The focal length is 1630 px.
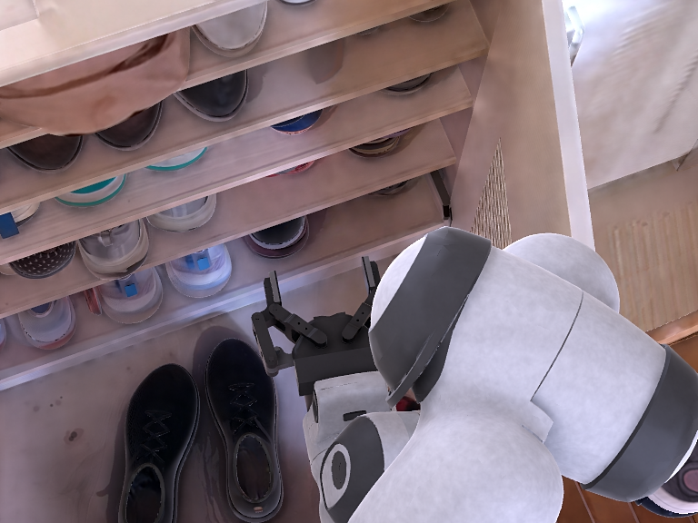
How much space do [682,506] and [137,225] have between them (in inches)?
31.60

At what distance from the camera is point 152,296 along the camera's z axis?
2158 millimetres

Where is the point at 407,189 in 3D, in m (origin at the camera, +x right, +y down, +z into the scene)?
(0.081, -0.100, 2.265)

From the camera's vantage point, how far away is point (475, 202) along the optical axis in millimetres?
1898

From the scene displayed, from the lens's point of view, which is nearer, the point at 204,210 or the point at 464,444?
the point at 464,444

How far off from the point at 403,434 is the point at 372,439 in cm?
2.7

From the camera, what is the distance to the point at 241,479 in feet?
7.246

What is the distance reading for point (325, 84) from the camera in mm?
1709

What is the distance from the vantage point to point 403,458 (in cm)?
95.6

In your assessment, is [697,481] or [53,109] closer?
[697,481]

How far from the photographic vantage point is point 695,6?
1767mm

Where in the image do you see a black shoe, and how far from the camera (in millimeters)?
(254,463), 2217 millimeters

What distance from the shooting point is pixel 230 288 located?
221.3 cm

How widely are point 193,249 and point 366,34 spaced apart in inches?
16.46

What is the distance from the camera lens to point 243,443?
7.308 feet

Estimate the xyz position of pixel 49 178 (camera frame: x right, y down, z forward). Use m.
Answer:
(-0.306, -0.085, 1.667)

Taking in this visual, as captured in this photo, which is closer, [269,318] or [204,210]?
[269,318]

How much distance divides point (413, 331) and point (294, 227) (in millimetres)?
1136
